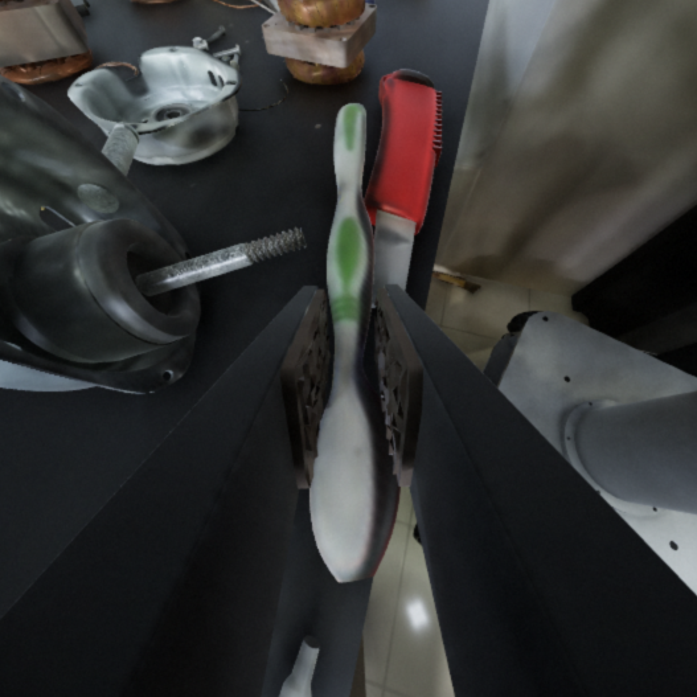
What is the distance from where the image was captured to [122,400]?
0.109 m

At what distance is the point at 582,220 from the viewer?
666 mm

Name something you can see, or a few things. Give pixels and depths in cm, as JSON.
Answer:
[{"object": "copper wound motor stator", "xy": [341, 28], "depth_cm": 16.9}, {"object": "grey motor end housing", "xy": [171, 94], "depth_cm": 17.9}]

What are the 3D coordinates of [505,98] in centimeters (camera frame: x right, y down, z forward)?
(32.5, -51.6, 49.4)

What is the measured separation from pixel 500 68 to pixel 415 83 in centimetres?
51.9

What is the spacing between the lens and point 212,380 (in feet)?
0.365

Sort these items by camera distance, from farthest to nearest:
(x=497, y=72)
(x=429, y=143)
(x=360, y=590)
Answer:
(x=497, y=72), (x=429, y=143), (x=360, y=590)

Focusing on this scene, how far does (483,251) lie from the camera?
2.799ft

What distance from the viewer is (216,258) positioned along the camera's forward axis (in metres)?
0.092

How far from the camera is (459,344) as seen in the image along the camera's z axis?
869mm

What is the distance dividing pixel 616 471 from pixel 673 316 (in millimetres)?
583

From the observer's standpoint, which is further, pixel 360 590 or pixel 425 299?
pixel 425 299

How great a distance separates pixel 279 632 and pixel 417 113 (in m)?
0.255

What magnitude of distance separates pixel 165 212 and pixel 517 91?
706mm

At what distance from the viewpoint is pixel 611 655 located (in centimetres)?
1.2

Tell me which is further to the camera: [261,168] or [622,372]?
[622,372]

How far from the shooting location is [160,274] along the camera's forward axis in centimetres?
9.3

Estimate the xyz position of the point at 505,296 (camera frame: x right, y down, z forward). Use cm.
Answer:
(58.8, -20.0, 93.3)
